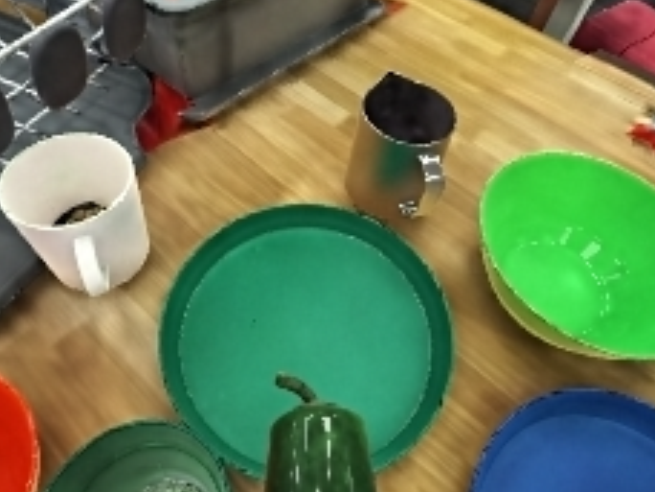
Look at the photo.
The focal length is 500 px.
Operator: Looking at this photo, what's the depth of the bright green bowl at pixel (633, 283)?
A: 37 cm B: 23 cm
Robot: A: 37 cm
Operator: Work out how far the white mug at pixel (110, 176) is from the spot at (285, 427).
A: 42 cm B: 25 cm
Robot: B: 25 cm
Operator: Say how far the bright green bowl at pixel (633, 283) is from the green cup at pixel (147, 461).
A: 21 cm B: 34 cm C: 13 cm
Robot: B: 34 cm
